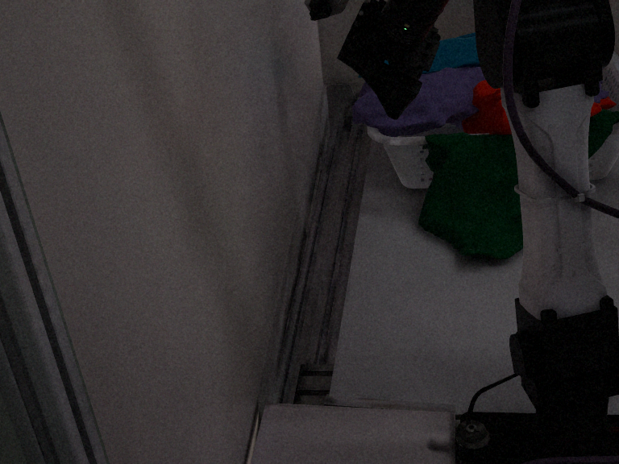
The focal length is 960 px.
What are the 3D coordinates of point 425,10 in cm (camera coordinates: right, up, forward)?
(12.3, 23.5, 101.2)

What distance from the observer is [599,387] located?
32.55 inches

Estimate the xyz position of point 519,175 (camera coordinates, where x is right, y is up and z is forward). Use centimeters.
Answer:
(17.6, 4.8, 79.8)

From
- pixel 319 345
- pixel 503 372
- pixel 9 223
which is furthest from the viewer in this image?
pixel 319 345

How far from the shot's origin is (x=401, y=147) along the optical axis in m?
1.230

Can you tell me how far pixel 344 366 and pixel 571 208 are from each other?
0.345 metres

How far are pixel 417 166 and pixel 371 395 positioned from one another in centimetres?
38.6

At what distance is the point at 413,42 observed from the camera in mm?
1058

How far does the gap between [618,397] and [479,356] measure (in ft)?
0.485

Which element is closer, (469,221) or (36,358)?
(36,358)

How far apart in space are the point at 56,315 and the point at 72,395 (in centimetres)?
5.1

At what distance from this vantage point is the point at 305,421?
3.110ft

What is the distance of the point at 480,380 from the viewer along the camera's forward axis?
0.980 m

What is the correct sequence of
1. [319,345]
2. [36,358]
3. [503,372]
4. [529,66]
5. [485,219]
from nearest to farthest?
[36,358] < [529,66] < [503,372] < [319,345] < [485,219]

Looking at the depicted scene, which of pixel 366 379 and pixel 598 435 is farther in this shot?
pixel 366 379

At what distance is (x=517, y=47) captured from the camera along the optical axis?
72.4 centimetres

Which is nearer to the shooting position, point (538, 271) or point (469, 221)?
point (538, 271)

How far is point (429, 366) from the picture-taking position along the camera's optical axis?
39.56 inches

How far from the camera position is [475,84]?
4.153ft

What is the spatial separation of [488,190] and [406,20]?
0.259 metres

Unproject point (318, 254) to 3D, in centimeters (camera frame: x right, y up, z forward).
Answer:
(1.2, -2.9, 127.0)

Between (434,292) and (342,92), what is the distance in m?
0.555

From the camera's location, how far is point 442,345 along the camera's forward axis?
1.031 meters
